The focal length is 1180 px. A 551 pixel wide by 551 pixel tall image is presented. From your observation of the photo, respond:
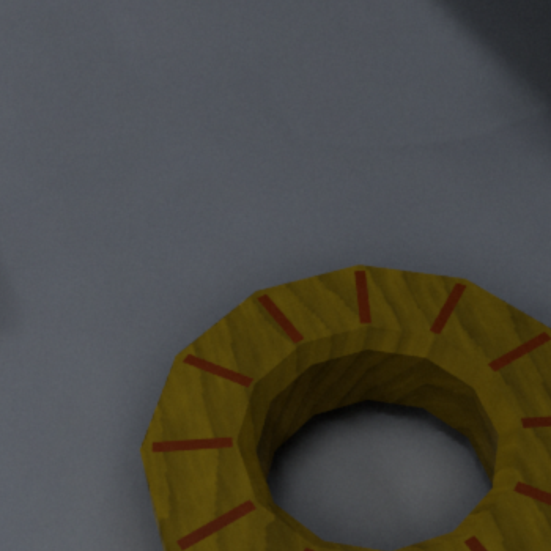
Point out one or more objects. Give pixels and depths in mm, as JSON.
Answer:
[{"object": "ring", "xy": [214, 395], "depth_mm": 140}]

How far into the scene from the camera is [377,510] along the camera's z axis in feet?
0.47

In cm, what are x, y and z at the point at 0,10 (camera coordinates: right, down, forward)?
(-5.2, -5.0, 22.4)

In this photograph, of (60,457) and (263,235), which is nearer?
(60,457)

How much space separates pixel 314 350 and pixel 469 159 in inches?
2.28

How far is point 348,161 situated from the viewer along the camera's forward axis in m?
0.19

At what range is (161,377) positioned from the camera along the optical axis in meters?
0.16

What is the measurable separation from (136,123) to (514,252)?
68mm

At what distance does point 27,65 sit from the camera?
21.2 centimetres

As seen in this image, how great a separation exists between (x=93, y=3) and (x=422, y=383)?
113 millimetres

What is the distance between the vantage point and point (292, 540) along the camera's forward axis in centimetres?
12.6

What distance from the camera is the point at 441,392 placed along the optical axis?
14.7 centimetres

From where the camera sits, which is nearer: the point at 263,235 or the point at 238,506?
the point at 238,506

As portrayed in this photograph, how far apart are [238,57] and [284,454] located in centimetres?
8.6

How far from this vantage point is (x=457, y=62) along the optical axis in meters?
0.21

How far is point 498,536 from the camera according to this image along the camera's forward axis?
0.12m

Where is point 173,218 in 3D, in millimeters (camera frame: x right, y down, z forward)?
(-16, -9, 182)

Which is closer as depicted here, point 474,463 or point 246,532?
point 246,532
